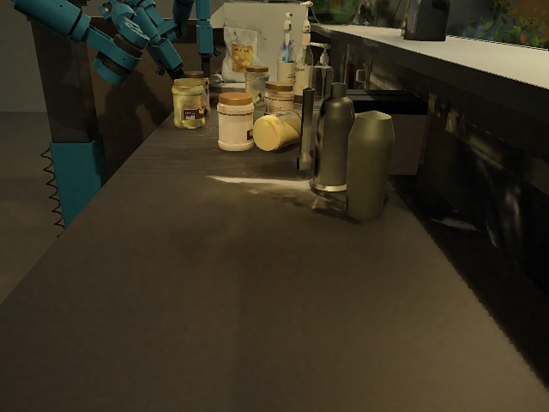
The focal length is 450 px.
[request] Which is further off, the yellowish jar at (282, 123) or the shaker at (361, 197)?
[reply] The yellowish jar.
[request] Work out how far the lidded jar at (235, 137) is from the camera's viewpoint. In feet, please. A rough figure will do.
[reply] 4 ft.
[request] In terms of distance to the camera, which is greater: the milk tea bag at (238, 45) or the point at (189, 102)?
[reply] The milk tea bag at (238, 45).
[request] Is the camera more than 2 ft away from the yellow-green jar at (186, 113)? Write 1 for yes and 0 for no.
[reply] 1
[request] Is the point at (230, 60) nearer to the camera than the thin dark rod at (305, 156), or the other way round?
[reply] The thin dark rod at (305, 156).
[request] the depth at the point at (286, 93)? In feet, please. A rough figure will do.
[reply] 4 ft.
